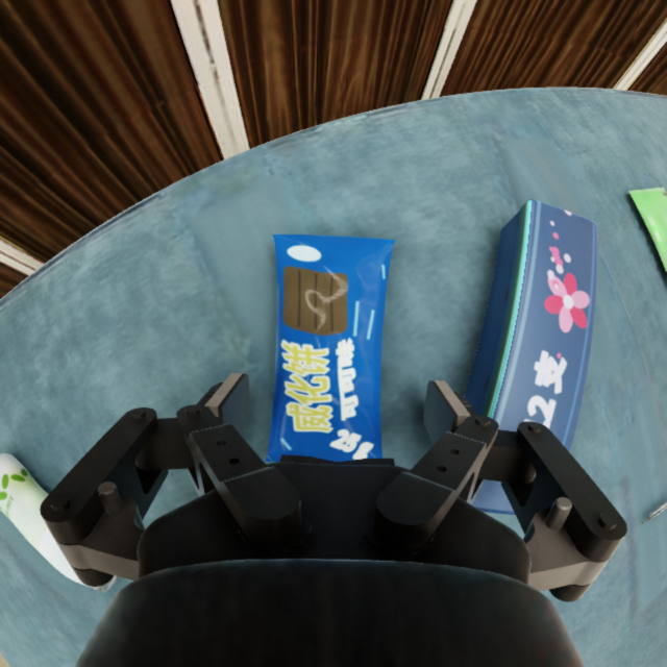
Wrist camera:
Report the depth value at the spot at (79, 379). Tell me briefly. 0.169 meters, roughly.
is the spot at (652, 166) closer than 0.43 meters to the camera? Yes.
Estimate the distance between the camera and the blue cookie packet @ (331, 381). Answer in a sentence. It's roughly 0.141 meters from the lens.
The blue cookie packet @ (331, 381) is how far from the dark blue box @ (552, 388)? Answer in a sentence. I get 0.101 meters.
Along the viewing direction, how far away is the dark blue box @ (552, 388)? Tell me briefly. Close to 0.131 meters.
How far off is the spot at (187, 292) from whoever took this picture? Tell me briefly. Roughly 0.179 meters.
